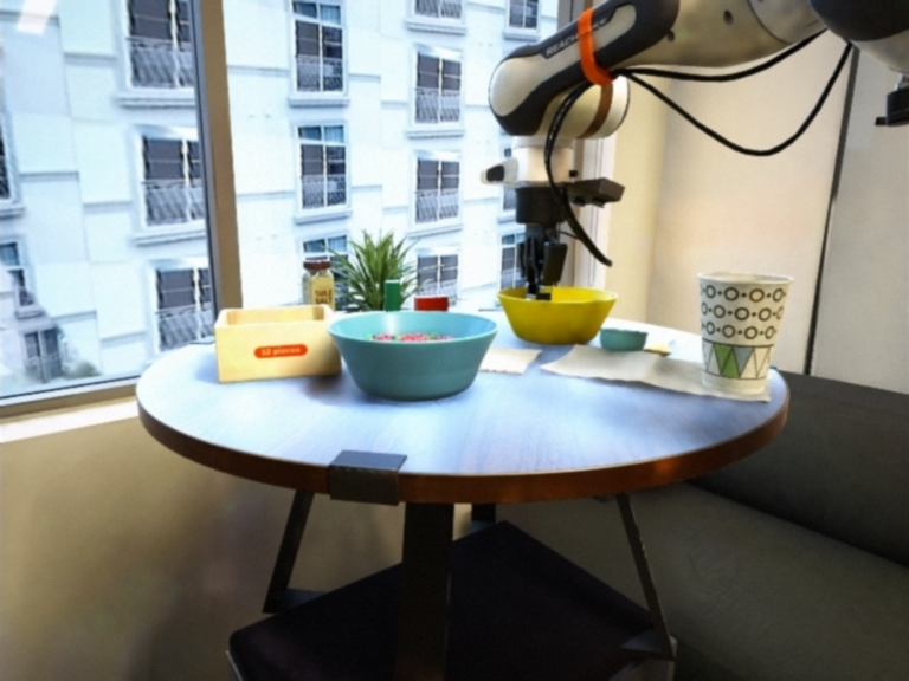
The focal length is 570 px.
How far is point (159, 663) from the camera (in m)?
1.242
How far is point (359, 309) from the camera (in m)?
1.478
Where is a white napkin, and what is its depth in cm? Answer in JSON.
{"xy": [503, 361], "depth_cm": 70.4}
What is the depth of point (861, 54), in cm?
163.0
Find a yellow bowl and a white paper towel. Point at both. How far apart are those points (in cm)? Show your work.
Yellow bowl: pixel (587, 312), depth ≈ 77.4 cm
White paper towel: pixel (592, 361), depth ≈ 69.9 cm
Offset in the image plane ≈ 6.4 cm
Depth offset = 77.4 - 69.9 = 7.5 cm
Distance = √(offset in the image plane² + depth offset²) = √(6.4² + 7.5²) = 9.9 cm
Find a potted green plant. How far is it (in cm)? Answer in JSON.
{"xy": [374, 271], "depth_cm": 144.8}
